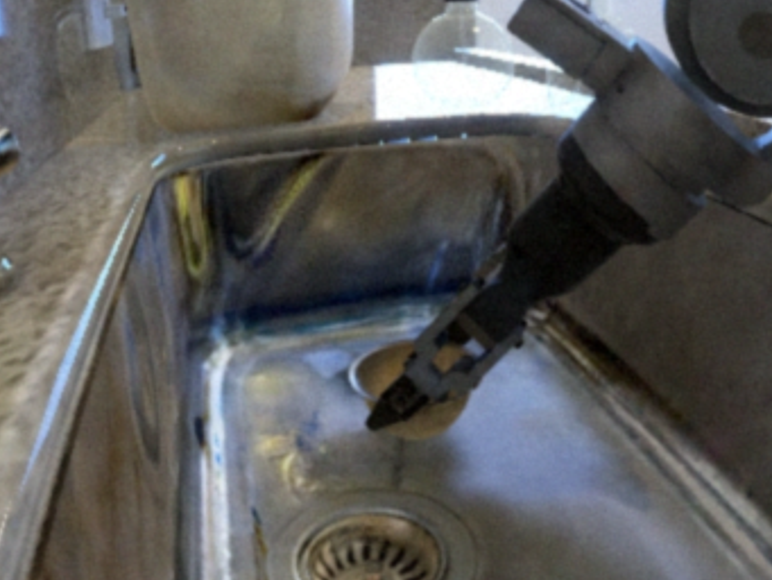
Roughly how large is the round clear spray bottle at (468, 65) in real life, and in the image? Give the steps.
Real span ≈ 9.4 cm
Edge pixels: (427, 24), (500, 97)
Apparent span = √((500 - 427)² + (97 - 24)²) = 103 px
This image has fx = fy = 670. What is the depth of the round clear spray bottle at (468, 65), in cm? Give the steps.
Distance = focal length · real span / apparent span = 670 · 9.4 / 103 = 61.1 cm
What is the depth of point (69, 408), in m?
0.182
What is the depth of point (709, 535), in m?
0.302
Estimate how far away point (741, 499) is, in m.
0.310
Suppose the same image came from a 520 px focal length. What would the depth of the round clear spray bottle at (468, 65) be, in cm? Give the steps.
Distance = focal length · real span / apparent span = 520 · 9.4 / 103 = 47.5 cm
